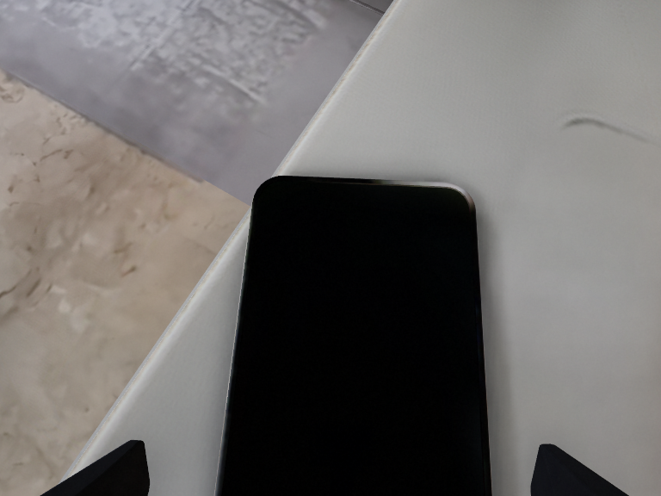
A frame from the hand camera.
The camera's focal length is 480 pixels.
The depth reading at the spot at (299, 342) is 5.9 inches.
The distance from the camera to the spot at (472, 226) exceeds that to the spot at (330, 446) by 0.9 inches.
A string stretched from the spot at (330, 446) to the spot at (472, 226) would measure 3.3 inches.
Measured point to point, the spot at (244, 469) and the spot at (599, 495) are 3.7 inches apart.
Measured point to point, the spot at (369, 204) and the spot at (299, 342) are 2.1 inches apart.
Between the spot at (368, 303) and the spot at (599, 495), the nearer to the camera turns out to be the spot at (599, 495).
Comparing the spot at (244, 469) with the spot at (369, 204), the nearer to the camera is the spot at (244, 469).
